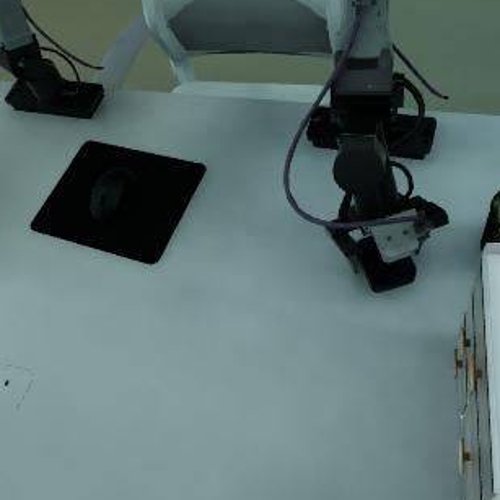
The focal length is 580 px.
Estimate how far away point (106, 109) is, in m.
1.118
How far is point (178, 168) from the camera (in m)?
0.999
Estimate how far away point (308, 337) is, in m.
0.794
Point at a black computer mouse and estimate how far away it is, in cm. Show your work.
Position in the image: (113, 188)
Endpoints: (95, 218), (126, 169)
Apparent size = sqrt((126 - 95)^2 + (218 - 169)^2) = 58 px
Real size: about 9.8 cm
Depth = focal length * real size / apparent size = 580 * 9.8 / 58 = 98.0 cm
